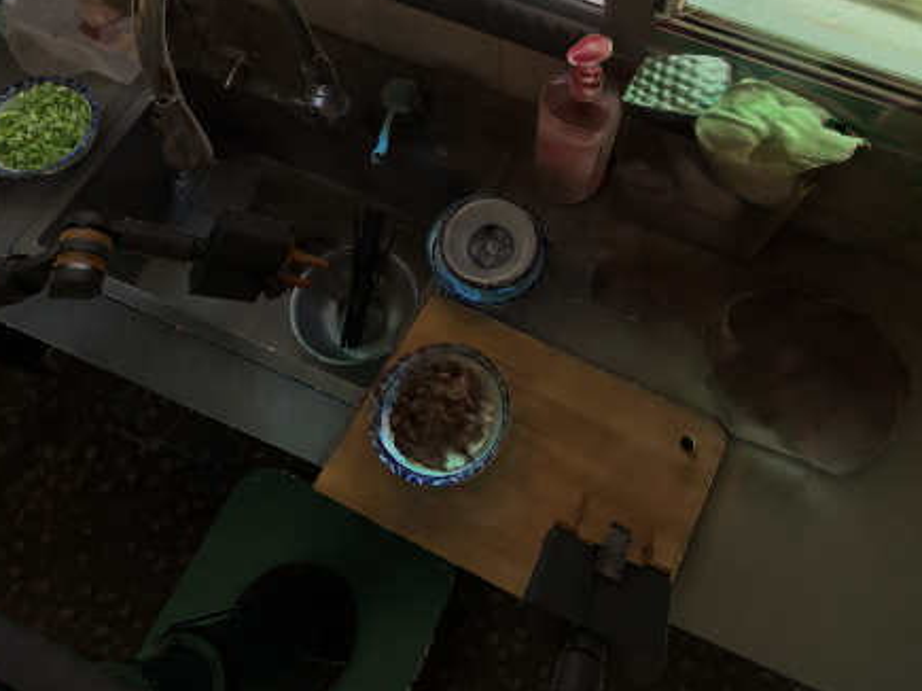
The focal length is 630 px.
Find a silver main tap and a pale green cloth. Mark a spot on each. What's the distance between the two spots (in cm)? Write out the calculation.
Silver main tap: at (191, 151), depth ≈ 72.9 cm
Pale green cloth: at (761, 170), depth ≈ 72.8 cm
Gap across the image ≈ 66.5 cm
Depth gap = 72.9 - 72.8 = 0.1 cm
Distance = √(gap across the image² + depth gap²) = √(66.5² + 0.1²) = 66.5 cm
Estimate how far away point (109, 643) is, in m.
1.40
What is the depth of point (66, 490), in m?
1.51
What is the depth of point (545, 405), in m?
0.84
